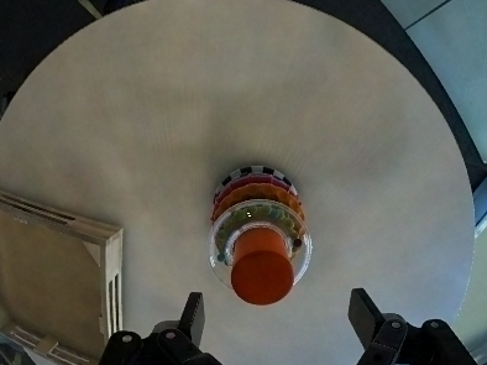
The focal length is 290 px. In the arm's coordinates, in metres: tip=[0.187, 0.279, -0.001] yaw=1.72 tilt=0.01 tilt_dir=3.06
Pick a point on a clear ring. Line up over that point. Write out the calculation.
Clear ring: at (220, 253)
Spot straight below the gripper: (275, 291)
Offset right in the picture ≈ -0.038 m
Offset up in the picture ≈ 0.009 m
Picture right, in the arm's axes = (cos(yaw), sin(yaw)) = (cos(1.72), sin(1.72)) = (-0.149, 0.989)
Picture up, in the arm's axes = (-sin(yaw), cos(yaw)) = (-0.989, -0.149)
Move = offset right * picture right + offset up * picture up = -0.038 * (-0.149, 0.989) + 0.009 * (-0.989, -0.149) = (-0.003, -0.039) m
Goal = tip + move = (0.187, 0.279) + (-0.003, -0.039) = (0.184, 0.240) m
Distance to move = sqrt((-0.003)^2 + (-0.039)^2) = 0.039 m
Already lined up (within 0.02 m)? 0.039 >= 0.02, so no
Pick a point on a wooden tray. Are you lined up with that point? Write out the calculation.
Wooden tray: at (66, 298)
Spot straight below the gripper: (275, 291)
Offset right in the picture ≈ -0.319 m
Offset up in the picture ≈ -0.160 m
Picture right, in the arm's axes = (cos(yaw), sin(yaw)) = (cos(1.72), sin(1.72)) = (-0.149, 0.989)
Picture up, in the arm's axes = (-sin(yaw), cos(yaw)) = (-0.989, -0.149)
Move = offset right * picture right + offset up * picture up = -0.319 * (-0.149, 0.989) + (-0.160) * (-0.989, -0.149) = (0.206, -0.292) m
Goal = tip + move = (0.187, 0.279) + (0.206, -0.292) = (0.393, -0.013) m
Distance to move = sqrt(0.206^2 + (-0.292)^2) = 0.357 m
Lined up (within 0.02 m)? 0.357 >= 0.02, so no
